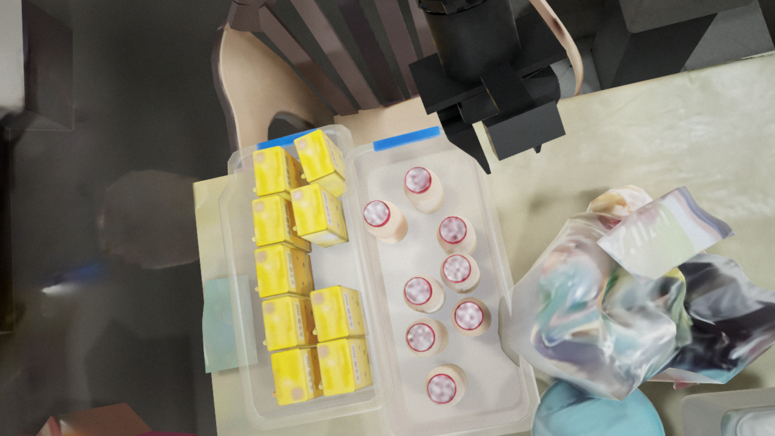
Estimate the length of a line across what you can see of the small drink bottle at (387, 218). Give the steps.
Actual size ~ 3.6 cm
Edge pixels: (372, 234), (398, 208)
Size in pixels = sqrt((398 - 372)**2 + (234 - 208)**2) = 37 px
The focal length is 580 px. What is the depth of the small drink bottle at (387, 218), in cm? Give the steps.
Depth = focal length * actual size / size in pixels = 580 * 3.6 / 37 = 56.4 cm
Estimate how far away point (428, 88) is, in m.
0.420
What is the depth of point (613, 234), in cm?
38.6
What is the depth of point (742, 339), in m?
0.418
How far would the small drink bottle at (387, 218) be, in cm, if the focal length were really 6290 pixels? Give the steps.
Depth = focal length * actual size / size in pixels = 6290 * 3.6 / 37 = 612.0 cm
